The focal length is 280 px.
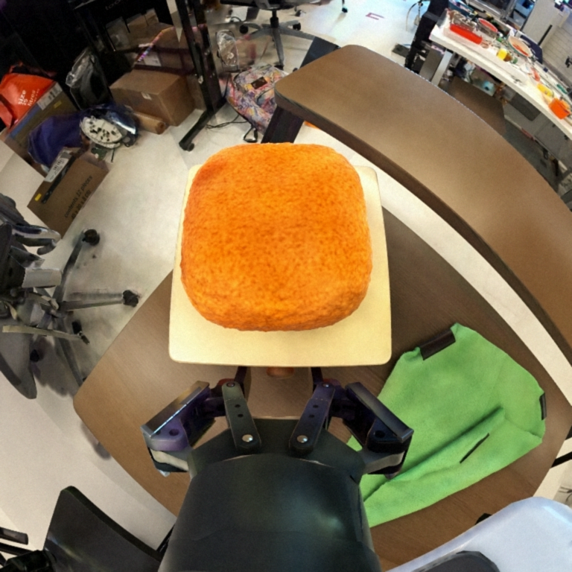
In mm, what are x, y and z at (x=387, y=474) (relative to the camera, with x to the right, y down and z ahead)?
(55, 101, 119)

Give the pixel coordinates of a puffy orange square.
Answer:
[302,241]

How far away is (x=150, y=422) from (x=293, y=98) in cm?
25.2

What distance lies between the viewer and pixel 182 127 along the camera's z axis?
1.217m

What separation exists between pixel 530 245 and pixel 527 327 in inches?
50.17

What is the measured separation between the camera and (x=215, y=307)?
0.391ft

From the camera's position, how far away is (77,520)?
203mm

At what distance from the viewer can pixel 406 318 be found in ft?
0.938

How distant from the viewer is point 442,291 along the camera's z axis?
0.293 meters

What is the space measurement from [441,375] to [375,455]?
7.84 inches

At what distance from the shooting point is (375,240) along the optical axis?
187 millimetres

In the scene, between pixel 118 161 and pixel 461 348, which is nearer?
pixel 461 348

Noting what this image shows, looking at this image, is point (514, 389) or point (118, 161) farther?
point (118, 161)

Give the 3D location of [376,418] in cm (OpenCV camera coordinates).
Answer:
(4.8, 7.1, 13.2)

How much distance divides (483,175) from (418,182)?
7.5cm

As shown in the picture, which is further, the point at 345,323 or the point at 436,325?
the point at 436,325

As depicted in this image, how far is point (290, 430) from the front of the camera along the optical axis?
0.130m

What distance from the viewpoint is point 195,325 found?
0.572 ft
